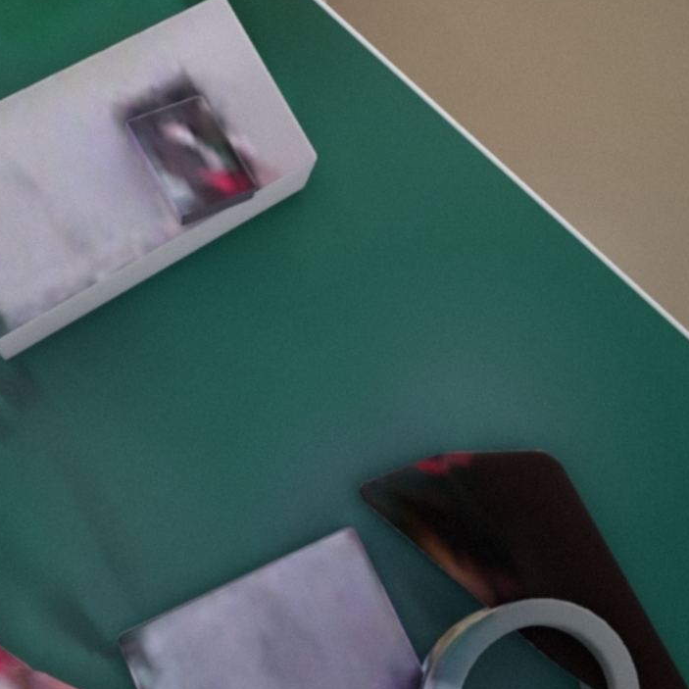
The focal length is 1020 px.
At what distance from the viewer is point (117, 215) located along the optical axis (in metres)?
0.536

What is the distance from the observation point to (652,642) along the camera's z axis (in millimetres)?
530

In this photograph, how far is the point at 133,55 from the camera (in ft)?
1.844

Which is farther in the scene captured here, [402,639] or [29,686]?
[402,639]

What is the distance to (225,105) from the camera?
56.2 centimetres

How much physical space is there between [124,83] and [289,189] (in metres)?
0.108

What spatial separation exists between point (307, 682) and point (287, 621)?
3.1 centimetres

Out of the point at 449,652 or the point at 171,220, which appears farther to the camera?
the point at 171,220

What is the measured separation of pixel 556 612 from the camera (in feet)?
1.678

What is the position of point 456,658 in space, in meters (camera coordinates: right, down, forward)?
(0.054, 0.151, 0.499)

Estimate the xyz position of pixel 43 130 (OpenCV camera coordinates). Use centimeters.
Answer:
(-16.0, -11.4, 54.3)

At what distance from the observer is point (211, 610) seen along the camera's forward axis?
0.523m

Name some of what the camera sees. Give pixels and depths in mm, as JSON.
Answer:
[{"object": "small dark rectangle", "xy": [195, 185], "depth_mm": 528}, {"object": "flat grey square", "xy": [272, 639], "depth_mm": 523}, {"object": "flat rectangular block", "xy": [44, 221], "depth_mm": 529}]

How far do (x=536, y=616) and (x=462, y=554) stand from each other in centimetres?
5.0

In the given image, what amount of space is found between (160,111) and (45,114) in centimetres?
6.3

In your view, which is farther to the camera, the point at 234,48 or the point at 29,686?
the point at 234,48

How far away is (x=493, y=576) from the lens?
53.0 cm

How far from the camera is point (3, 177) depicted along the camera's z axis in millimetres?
533
